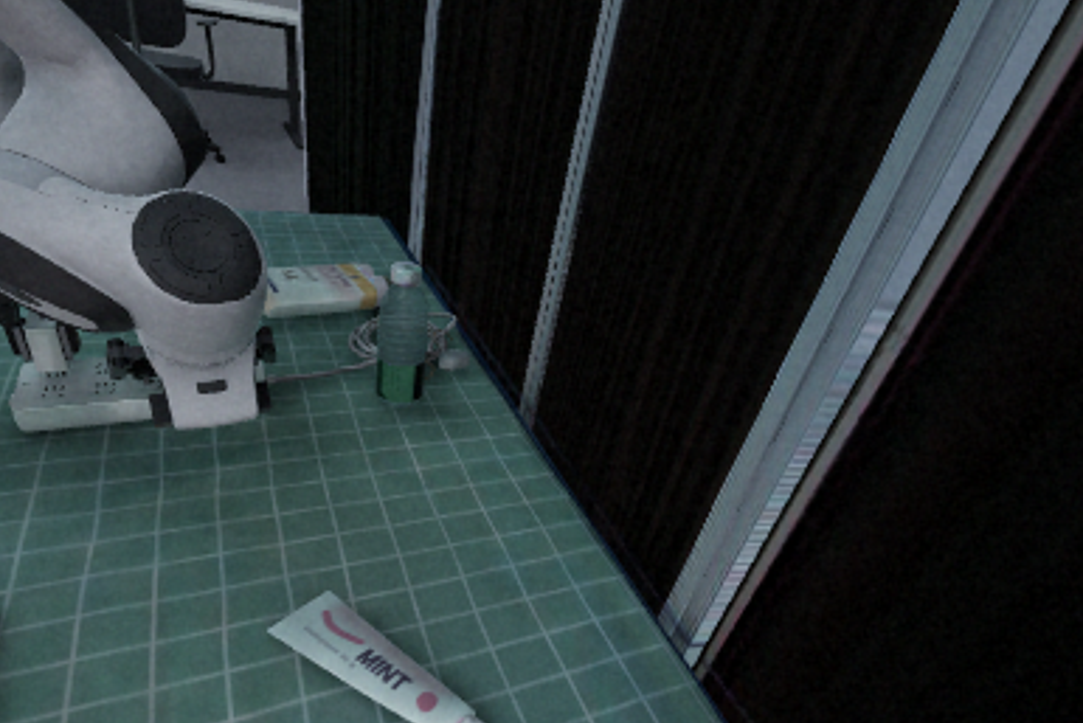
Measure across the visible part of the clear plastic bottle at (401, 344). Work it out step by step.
Real size: about 14.2 cm
Opposite edges: (397, 404), (406, 287)
Size in the image = sqrt((406 - 397)^2 + (404 - 287)^2) = 117 px
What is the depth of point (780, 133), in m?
0.570
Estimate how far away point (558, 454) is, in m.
1.078
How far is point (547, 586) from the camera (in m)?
0.551
